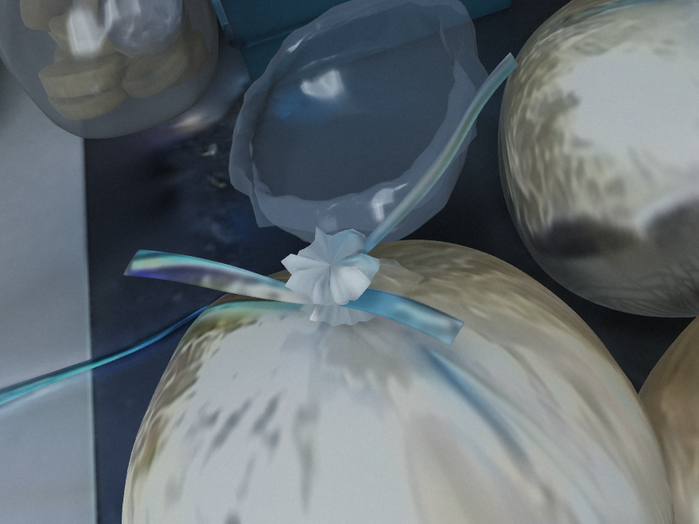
Which one is less deep in the scene, the spot at column 228, row 320 or the spot at column 379, row 293? Answer: The spot at column 379, row 293
How far off is the spot at column 223, row 272 from whoever took this picture? Answer: 31.4 cm
How far does the camera sit from the spot at column 391, row 504? Answer: 23.8 cm
I need to know which of the spot at column 687, row 439 and the spot at column 629, row 269 is farther from the camera. Answer: The spot at column 629, row 269
Range to the spot at column 499, row 347? Answer: 27.8 cm
Give the 3D distance separating the spot at column 687, row 439 and the spot at column 228, row 320. Answer: 20.0 cm
